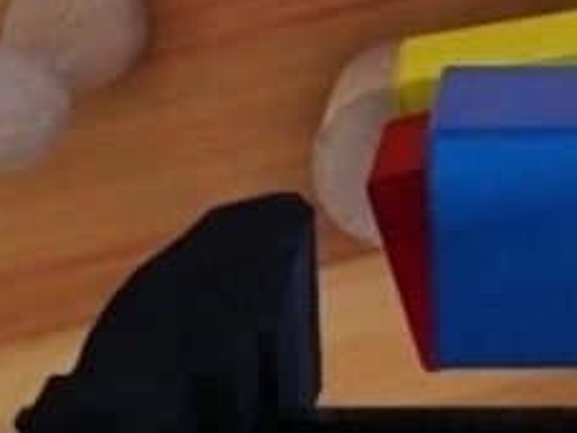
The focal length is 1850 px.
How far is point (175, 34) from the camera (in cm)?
33.1
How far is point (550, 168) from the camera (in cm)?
21.5
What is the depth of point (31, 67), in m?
0.276
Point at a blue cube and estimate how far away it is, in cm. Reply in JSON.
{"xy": [563, 254], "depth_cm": 21.8}
